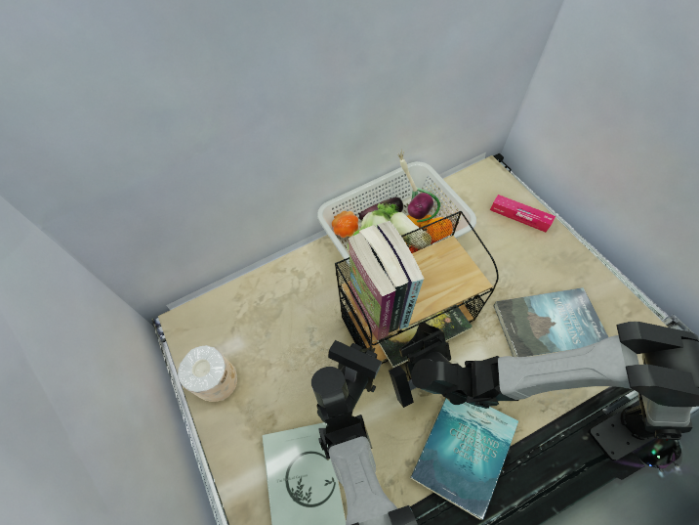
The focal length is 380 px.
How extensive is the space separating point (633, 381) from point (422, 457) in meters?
0.430

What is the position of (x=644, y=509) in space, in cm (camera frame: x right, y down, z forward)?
(57.1, 48.9, 75.3)

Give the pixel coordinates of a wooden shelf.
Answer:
(439,289)

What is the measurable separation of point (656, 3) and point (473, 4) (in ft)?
1.063

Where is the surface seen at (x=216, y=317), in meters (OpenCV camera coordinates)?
(-0.368, 0.154, 0.997)

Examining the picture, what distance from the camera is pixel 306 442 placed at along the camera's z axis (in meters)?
0.805

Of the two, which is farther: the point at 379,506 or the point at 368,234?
the point at 368,234

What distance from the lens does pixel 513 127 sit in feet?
4.083

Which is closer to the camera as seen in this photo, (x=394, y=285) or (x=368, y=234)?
(x=394, y=285)

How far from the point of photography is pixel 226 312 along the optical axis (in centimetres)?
100.5

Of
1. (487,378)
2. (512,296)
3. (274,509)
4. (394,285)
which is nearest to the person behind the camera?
(394,285)

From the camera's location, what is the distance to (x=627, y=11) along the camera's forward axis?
875mm

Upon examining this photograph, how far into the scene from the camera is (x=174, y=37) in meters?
0.602

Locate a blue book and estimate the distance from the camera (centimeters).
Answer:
(447,459), 78.3 centimeters

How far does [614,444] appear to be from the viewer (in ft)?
2.659

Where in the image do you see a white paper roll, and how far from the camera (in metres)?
(206, 371), 0.827 metres

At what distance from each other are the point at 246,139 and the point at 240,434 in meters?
0.650

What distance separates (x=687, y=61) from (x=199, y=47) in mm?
880

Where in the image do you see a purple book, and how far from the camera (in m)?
[370, 279], 0.637 m

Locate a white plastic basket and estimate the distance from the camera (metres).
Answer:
[325,219], 1.058 metres

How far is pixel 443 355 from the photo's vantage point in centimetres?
82.3

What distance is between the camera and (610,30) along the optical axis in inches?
35.98
